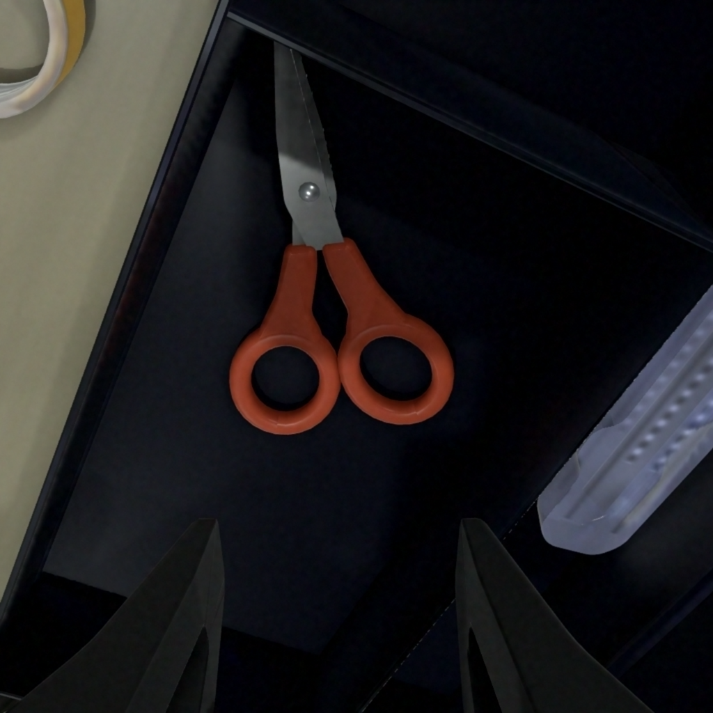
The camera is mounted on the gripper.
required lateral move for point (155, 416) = left
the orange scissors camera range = 16.2 centimetres
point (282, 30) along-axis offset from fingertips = 4.0 centimetres
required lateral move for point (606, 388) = right
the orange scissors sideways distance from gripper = 0.7 centimetres left
